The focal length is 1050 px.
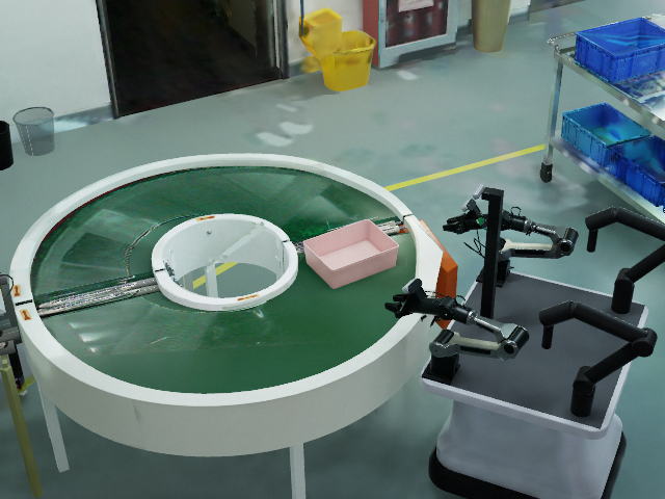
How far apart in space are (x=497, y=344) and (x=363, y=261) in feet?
2.41

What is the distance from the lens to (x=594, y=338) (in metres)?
3.81

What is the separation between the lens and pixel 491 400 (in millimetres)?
3552

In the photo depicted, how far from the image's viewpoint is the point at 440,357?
3.57m

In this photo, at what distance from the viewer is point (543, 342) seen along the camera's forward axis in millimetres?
3399

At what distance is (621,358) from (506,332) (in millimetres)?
368

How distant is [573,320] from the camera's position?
3.89 meters

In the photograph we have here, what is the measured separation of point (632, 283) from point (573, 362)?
39.0cm

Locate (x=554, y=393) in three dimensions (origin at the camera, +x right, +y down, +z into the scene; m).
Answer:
(0.755, 0.490, 3.573)

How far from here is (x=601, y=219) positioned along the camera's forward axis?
374.8 cm

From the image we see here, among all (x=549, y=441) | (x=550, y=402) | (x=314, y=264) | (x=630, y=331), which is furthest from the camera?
(x=314, y=264)

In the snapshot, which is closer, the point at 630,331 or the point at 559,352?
the point at 630,331

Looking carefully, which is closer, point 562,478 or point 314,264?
point 562,478

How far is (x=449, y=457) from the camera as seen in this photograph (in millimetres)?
3966

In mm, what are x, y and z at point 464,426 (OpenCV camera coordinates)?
(492, 657, 3894)

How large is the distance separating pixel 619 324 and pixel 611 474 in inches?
38.04

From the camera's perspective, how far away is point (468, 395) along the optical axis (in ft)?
11.74

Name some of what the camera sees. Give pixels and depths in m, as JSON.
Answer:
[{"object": "pink box", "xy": [358, 255], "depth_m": 4.194}]
